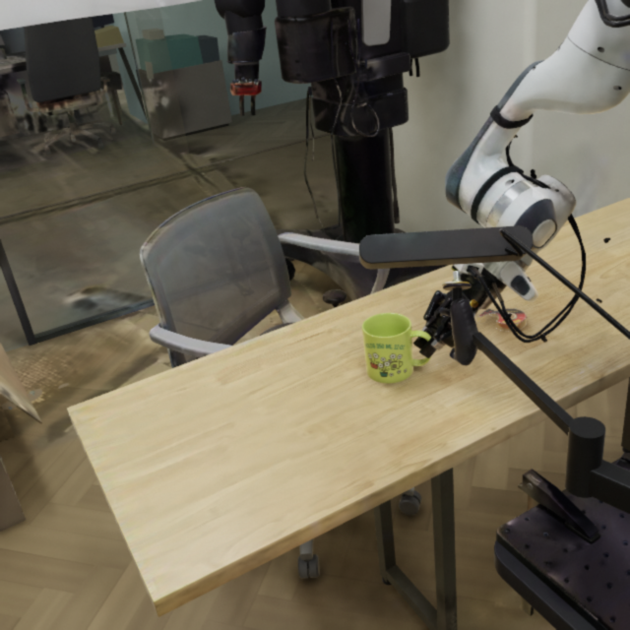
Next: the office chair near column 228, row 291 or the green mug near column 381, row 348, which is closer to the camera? green mug
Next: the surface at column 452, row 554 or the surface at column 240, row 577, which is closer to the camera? surface at column 452, row 554
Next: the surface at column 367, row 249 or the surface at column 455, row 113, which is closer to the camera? surface at column 367, row 249
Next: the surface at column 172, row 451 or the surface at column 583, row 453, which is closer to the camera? surface at column 583, row 453
